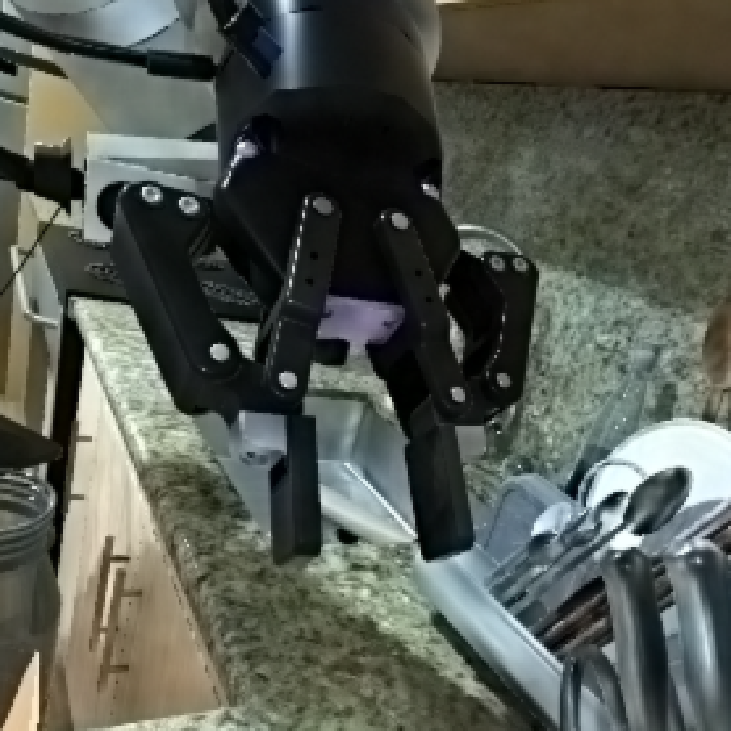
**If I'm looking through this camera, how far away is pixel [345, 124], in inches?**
8.5

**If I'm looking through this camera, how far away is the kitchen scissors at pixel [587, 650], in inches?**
11.9

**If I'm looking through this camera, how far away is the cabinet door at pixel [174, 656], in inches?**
28.8

